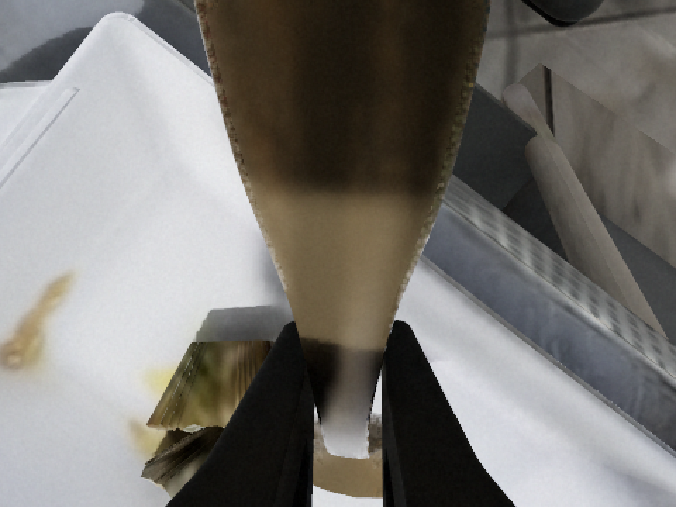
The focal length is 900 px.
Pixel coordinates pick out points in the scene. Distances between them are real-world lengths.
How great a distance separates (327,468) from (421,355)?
10.5 cm

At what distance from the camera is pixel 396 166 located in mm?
65

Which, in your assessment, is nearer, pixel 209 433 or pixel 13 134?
pixel 13 134

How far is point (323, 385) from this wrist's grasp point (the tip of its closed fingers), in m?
0.018

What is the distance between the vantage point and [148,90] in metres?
0.205

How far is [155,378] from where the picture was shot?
26.4cm

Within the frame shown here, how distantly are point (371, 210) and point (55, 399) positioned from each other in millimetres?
209

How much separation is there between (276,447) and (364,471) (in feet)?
0.397

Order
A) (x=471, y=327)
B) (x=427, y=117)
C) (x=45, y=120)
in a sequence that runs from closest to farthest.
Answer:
(x=427, y=117) < (x=45, y=120) < (x=471, y=327)

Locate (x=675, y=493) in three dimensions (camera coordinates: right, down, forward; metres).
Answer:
(0.087, 0.062, 0.232)

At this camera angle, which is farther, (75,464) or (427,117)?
(75,464)

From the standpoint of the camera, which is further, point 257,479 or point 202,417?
point 202,417

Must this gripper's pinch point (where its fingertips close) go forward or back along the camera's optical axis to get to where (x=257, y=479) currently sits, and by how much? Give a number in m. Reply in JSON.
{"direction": "back", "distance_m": 0.039}

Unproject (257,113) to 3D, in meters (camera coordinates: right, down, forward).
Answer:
(-0.006, -0.010, 0.063)

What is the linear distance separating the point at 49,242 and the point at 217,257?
0.044m

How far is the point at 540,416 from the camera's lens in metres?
0.242

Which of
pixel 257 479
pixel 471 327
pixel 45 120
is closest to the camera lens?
pixel 257 479

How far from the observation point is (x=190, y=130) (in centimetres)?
21.3

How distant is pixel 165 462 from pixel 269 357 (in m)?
0.142

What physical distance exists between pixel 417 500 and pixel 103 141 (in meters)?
0.152

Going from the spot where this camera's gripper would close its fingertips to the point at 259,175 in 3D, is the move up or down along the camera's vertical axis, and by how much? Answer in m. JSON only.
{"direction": "up", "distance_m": 0.019}

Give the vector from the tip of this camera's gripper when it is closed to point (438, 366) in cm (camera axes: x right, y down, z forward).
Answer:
(2.7, 1.9, 13.1)

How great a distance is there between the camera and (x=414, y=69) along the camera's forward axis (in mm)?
56

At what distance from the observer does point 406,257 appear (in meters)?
0.077

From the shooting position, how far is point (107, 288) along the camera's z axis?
0.254 m

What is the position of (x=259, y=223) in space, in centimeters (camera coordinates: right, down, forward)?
(-0.7, -0.3, 7.6)

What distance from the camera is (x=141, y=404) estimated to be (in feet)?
0.878
